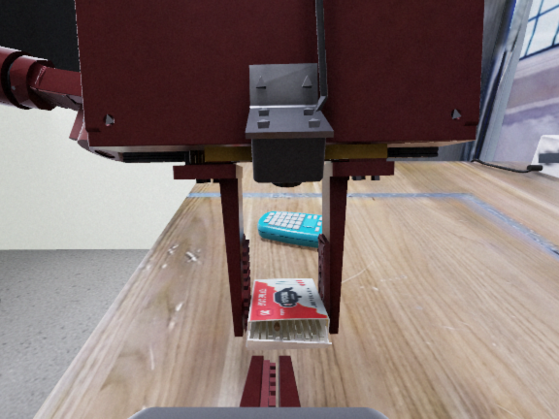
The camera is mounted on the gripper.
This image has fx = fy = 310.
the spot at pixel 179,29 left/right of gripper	Left.
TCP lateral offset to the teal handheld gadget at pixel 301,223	Right 0.033 m.
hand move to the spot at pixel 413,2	Right 0.056 m, up 0.139 m, forward 0.031 m.
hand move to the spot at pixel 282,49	Right 0.004 m, up 0.120 m, forward 0.031 m.
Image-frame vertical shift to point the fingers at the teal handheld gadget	Up.
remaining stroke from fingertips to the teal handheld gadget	0.285 m.
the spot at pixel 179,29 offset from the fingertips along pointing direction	0.029 m.
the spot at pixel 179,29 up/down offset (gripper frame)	Up 0.128 m.
